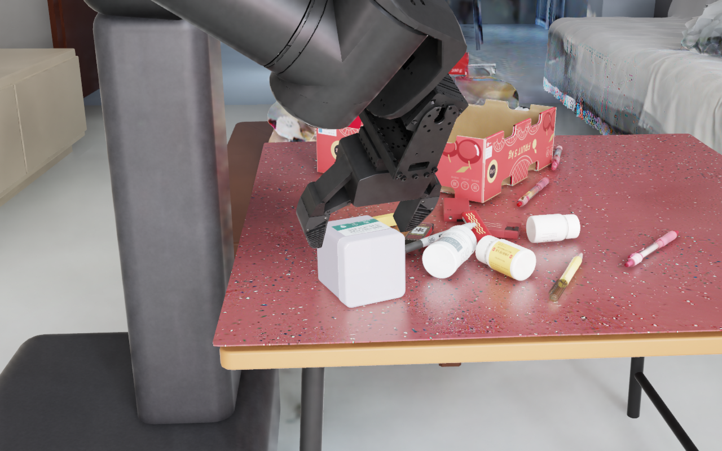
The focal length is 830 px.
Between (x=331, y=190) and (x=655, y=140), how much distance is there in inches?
36.15

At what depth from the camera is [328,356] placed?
0.790 m

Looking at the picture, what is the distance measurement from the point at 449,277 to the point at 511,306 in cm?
9.9

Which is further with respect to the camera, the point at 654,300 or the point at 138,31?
the point at 138,31

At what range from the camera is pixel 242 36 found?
59.0 centimetres

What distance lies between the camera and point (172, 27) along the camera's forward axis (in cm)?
100.0

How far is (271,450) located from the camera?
125.3 centimetres

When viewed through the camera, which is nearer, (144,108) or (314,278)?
(314,278)

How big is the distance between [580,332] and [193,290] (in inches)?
21.47

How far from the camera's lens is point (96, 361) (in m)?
1.358

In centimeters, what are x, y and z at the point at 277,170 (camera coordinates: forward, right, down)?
(133.7, -13.5, -8.9)

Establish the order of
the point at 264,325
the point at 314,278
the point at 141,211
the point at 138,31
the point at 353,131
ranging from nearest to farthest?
the point at 264,325 < the point at 314,278 < the point at 138,31 < the point at 141,211 < the point at 353,131

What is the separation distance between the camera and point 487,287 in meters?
0.899

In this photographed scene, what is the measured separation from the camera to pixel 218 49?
112.6 centimetres

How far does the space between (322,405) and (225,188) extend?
1.306 feet

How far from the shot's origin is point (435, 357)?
79.6cm

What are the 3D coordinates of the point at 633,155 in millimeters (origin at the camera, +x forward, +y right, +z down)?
(1402, 460, -118)
